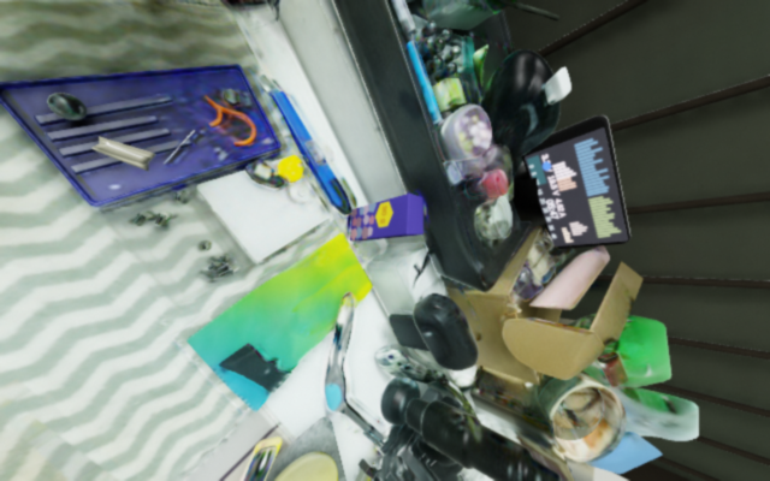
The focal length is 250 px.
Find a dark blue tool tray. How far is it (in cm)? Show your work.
Pixel: (163, 110)
Opposite edges: (136, 71), (145, 192)
Size in pixels = sqrt((145 - 136)^2 + (192 - 71)^2) = 121 px
True size ≈ 7.7 cm
Distance = focal length * true size / size in pixels = 250 * 7.7 / 121 = 15.9 cm
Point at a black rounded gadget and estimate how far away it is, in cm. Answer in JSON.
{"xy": [452, 350], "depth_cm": 21.2}
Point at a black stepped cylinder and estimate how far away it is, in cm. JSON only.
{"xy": [471, 439], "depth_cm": 21.4}
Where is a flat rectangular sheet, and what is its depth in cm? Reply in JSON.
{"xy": [279, 327], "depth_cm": 20.8}
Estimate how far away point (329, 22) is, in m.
0.201
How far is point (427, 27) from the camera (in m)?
0.182
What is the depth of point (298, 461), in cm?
20.2
